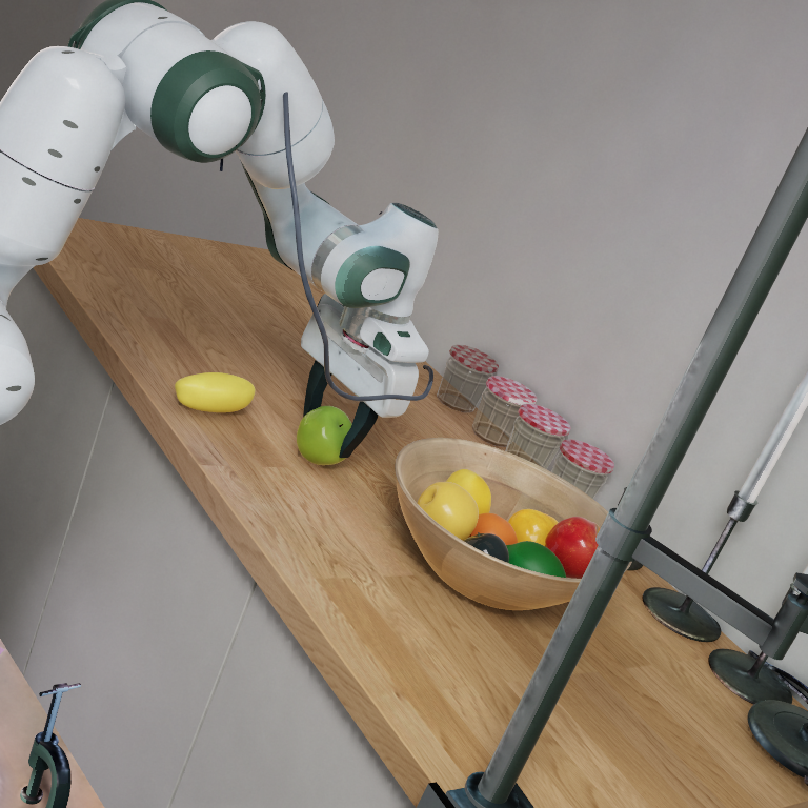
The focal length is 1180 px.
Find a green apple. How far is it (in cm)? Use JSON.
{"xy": [321, 431], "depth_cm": 160.3}
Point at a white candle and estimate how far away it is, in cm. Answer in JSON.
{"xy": [791, 417], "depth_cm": 151.9}
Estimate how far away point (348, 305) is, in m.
1.460
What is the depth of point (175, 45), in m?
1.089
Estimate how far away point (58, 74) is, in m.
1.050
